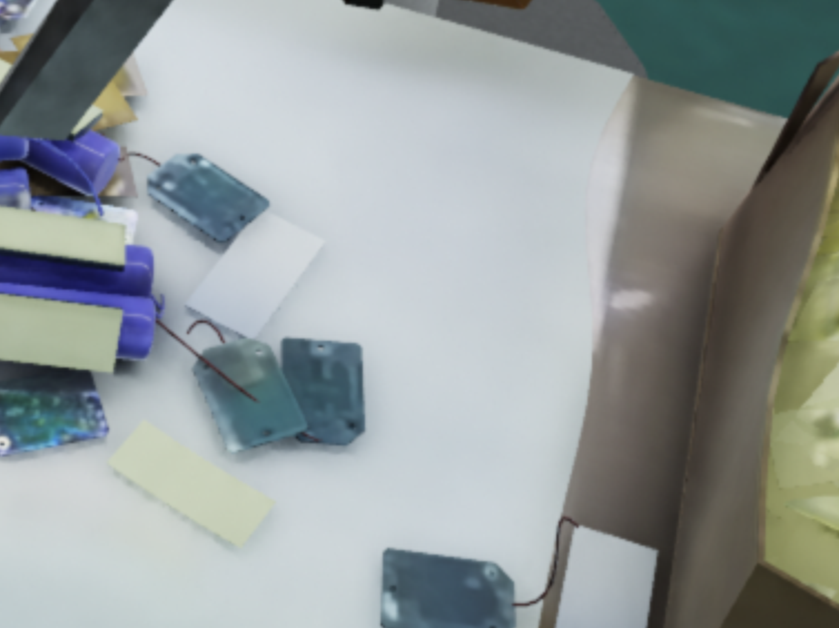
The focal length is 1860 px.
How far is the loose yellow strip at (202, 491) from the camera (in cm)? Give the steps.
True size ≈ 4.4 cm
Edges: (124, 443), (257, 525)
Size in pixels = √((257 - 124)² + (525 - 443)²) = 156 px
Distance = focal length · true size / size in pixels = 1860 · 4.4 / 156 = 52.5 cm
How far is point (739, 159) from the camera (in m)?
0.644
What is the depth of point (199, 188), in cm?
59.4
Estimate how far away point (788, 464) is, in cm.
49.1
